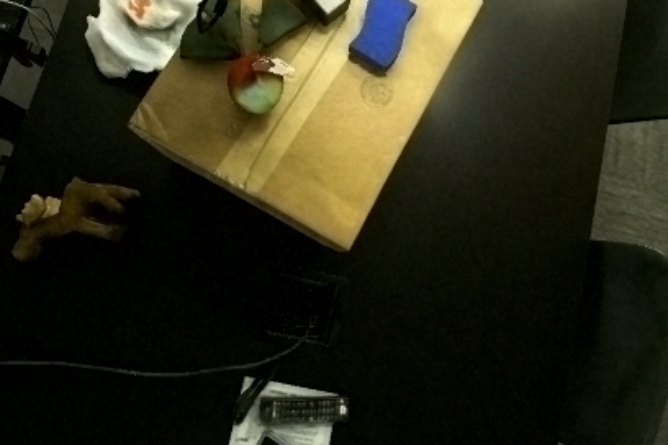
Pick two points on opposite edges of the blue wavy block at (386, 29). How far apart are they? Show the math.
Real size ≈ 6.5 cm
Endpoints: (363, 19), (404, 37)
Size in pixels = √((404 − 363)² + (37 − 19)²) = 45 px
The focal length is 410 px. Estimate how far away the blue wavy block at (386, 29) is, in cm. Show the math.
Distance from the camera = focal length × real size / size in pixels = 410 × 6.5 / 45 = 59.2 cm
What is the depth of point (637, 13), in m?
1.241
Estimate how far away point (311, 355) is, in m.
0.829
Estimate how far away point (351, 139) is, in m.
0.609
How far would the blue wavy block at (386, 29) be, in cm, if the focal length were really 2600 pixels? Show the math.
Distance from the camera = focal length × real size / size in pixels = 2600 × 6.5 / 45 = 375.6 cm
